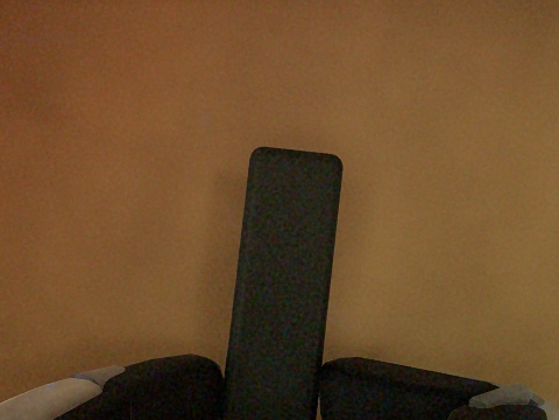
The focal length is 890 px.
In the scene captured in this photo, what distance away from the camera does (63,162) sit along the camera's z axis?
0.818 feet

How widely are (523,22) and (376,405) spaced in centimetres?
13.5

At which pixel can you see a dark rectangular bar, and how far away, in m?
(291, 240), 0.185 m

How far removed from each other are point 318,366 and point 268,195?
37 millimetres

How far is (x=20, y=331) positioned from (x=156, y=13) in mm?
96

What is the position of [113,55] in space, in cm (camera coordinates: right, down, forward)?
(-4.7, -4.4, 25.4)

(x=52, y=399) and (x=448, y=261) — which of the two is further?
(x=448, y=261)

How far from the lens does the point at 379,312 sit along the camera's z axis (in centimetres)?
24.0

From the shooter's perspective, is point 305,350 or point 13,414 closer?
point 13,414

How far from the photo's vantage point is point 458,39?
0.25m

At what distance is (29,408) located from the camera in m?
0.15

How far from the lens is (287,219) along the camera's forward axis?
185mm

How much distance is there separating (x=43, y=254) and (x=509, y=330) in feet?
0.42

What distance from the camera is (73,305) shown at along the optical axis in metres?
0.24

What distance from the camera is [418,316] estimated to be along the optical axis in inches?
9.44

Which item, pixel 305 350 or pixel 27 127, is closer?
pixel 305 350

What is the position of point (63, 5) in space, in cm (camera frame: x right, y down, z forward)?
(-6.2, -5.8, 25.7)

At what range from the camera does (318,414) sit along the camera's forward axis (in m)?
0.24
